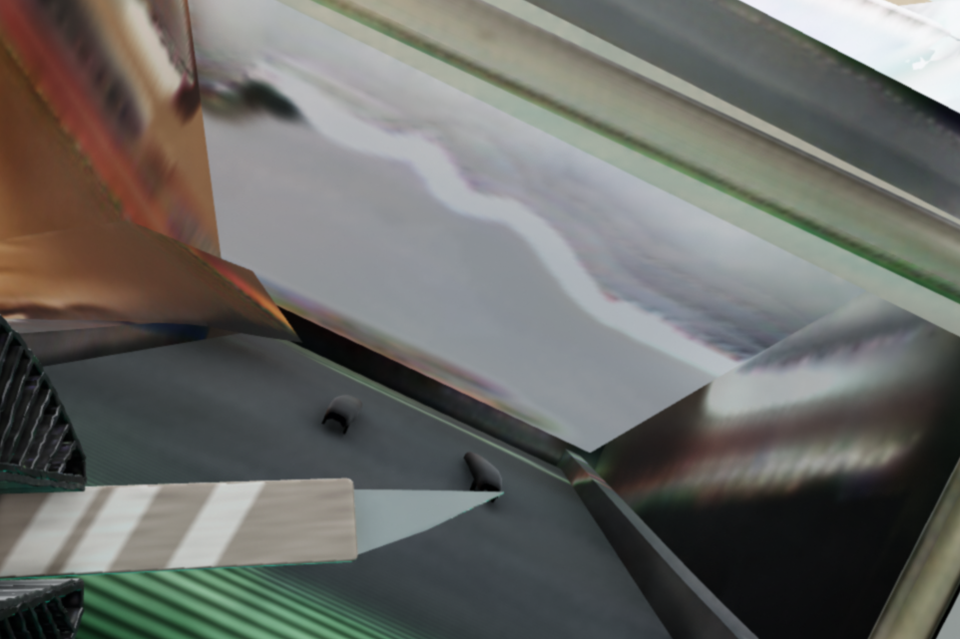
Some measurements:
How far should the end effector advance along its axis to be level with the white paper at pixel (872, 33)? Along the tool axis, the white paper sits beyond the tool tip by 19.0 cm.
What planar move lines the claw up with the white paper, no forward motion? Along its own axes, the gripper should go toward the white paper by 20.6 cm right and 16.6 cm up.
